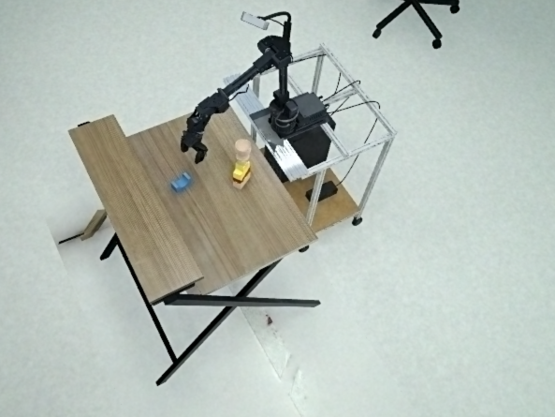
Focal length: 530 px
nearest to cam (the spot at (314, 140)|the wooden egg cup located at (243, 151)) = the wooden egg cup located at (243, 151)
lens-to-spot at (138, 241) distance = 1.5m
more remote of the spot at (304, 151) and the spot at (229, 226) = the spot at (304, 151)
depth of the spot at (279, 56) = 1.5m
less depth (the spot at (161, 269) vs the spot at (284, 126)) = the spot at (161, 269)
point-to-point distance the spot at (314, 140)–the wooden egg cup located at (243, 151) = 0.7m
point-to-point distance the spot at (304, 151)–the spot at (138, 241) = 1.0m
